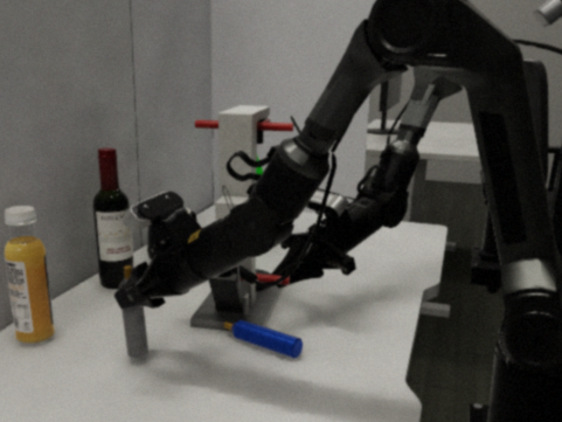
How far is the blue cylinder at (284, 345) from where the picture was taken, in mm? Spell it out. Seven hundred eighty-six millimetres.
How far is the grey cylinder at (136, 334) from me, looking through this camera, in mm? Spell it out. Seven hundred fifty-five millimetres.
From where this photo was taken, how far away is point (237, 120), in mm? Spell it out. Eight hundred forty-seven millimetres.
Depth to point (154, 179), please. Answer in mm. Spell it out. One thousand two hundred sixty-eight millimetres.
